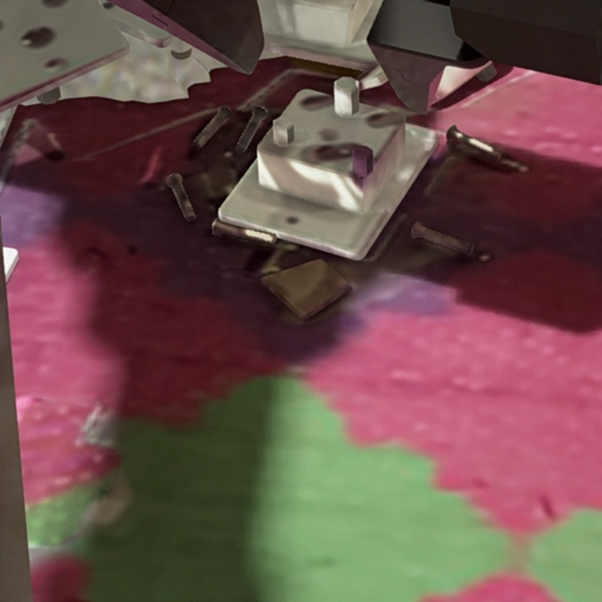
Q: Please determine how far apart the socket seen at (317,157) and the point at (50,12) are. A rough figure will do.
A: roughly 9 cm
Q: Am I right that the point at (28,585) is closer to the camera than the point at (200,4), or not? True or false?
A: true
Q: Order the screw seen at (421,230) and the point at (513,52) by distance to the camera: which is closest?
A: the point at (513,52)
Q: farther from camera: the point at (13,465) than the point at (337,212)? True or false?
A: false
